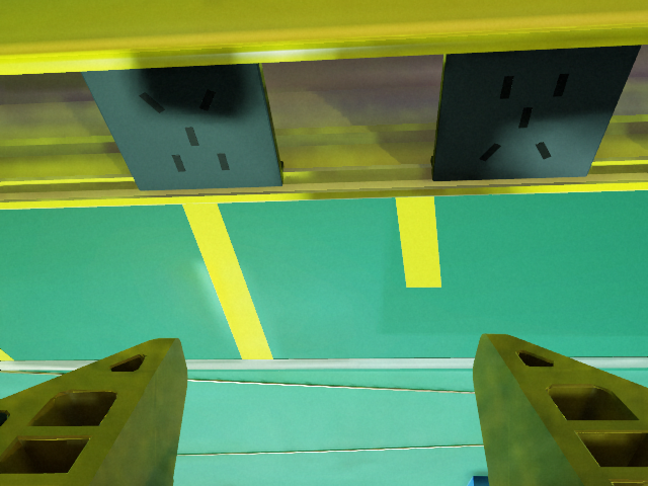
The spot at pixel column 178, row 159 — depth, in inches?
7 inches, roughly.
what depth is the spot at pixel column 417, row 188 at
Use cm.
Close to 17 centimeters.
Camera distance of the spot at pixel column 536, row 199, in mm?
That's 251 millimeters.
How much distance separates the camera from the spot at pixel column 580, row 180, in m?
The spot at pixel column 580, row 180 sits about 0.17 meters away.
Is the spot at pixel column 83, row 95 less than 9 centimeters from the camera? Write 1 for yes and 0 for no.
0
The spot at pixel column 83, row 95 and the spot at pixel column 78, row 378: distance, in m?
Looks like 0.13 meters.
